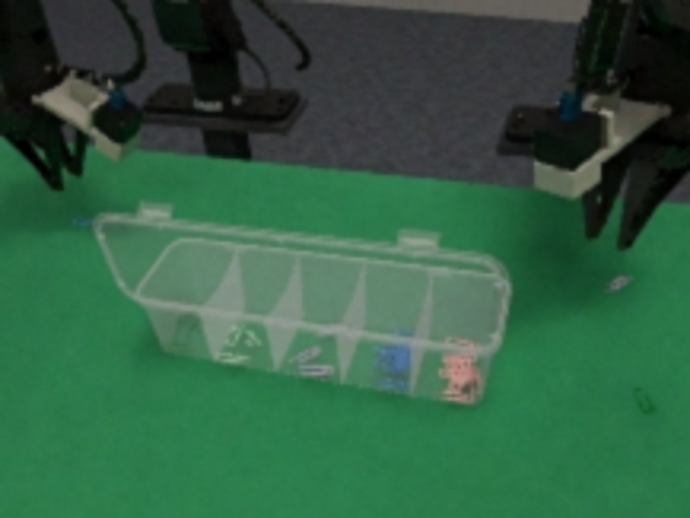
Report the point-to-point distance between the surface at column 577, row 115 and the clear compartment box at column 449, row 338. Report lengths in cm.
My estimate is 15.5 centimetres.
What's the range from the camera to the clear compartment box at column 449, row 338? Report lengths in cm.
Roughly 48.5 centimetres from the viewpoint.
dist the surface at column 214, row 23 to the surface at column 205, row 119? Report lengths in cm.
~12.4 centimetres
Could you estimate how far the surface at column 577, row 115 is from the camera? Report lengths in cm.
Roughly 46.6 centimetres from the viewpoint.
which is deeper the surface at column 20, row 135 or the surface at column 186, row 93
It's the surface at column 186, row 93.
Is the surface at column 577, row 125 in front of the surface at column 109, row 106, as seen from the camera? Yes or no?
yes
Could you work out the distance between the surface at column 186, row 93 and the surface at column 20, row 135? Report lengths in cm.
roughly 33.4 centimetres
